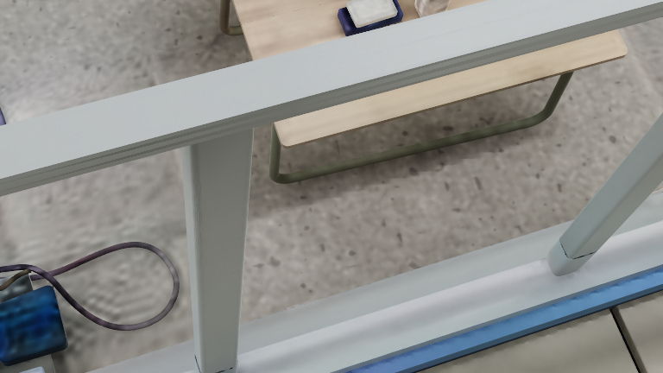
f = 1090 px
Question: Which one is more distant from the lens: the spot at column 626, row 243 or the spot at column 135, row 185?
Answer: spot at column 135, row 185

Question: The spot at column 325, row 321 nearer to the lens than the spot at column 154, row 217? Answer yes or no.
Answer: yes

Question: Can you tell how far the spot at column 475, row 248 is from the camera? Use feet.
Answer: 8.8

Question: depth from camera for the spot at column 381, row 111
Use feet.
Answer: 7.5

